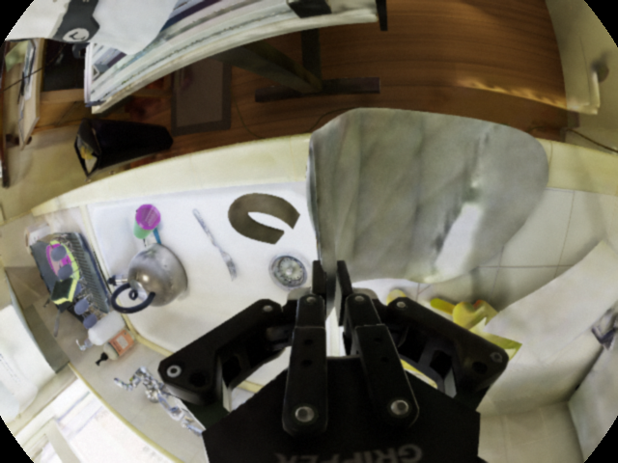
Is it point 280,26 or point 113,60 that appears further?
point 113,60

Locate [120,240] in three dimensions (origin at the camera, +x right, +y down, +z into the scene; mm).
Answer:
(-607, 30, 637)

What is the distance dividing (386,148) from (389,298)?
0.189 m

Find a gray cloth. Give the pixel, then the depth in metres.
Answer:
[396,195], 0.231 metres

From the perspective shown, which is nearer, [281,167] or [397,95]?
[281,167]

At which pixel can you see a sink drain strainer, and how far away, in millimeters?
(286, 267), 602 millimeters

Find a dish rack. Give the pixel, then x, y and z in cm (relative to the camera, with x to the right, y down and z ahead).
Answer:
(89, 282), at (-76.6, 17.7, 61.3)

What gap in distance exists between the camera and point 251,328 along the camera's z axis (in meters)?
0.089

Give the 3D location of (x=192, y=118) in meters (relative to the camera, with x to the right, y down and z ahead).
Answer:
(-0.721, -0.703, 1.310)

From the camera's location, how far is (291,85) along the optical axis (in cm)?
79.7

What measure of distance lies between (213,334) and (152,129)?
5.430ft

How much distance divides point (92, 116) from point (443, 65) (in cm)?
210.5

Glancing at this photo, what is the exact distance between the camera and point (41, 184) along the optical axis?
2.954 feet

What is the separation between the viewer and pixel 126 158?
1055 millimetres

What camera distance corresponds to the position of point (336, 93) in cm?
94.8

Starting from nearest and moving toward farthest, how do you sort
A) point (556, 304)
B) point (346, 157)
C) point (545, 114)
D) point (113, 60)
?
point (346, 157), point (556, 304), point (113, 60), point (545, 114)

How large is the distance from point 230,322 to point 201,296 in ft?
2.326

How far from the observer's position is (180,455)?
1.092 feet

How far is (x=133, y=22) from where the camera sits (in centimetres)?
17.1

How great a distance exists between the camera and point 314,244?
1.752 ft

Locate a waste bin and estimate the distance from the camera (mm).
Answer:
[146, 139], 1167 mm

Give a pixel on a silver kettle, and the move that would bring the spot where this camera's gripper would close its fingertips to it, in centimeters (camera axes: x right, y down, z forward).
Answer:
(154,259), offset (-45.0, 5.5, 45.8)
